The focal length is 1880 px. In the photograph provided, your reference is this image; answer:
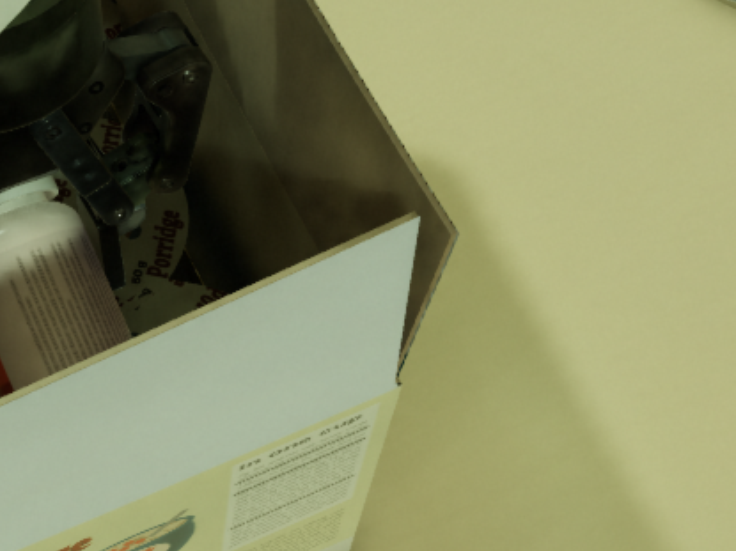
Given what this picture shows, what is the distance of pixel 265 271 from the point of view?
71.3 cm

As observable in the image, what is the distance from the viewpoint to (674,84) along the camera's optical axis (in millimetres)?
902

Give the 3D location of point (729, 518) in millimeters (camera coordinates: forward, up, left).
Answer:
(808, -104, -154)

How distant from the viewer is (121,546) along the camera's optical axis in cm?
62.3

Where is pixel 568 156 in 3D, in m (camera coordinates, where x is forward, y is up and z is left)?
(0.878, 0.055, -0.093)

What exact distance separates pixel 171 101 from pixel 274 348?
103mm

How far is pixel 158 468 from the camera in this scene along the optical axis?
0.576 meters

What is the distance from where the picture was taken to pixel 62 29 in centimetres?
53.0

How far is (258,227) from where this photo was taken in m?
0.697

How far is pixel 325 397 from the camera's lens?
593 mm

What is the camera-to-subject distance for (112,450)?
1.798 ft

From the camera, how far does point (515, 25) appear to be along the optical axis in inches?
35.71

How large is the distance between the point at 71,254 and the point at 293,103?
0.325 feet

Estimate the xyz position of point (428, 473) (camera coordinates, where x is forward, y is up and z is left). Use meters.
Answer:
(0.802, -0.084, -0.026)
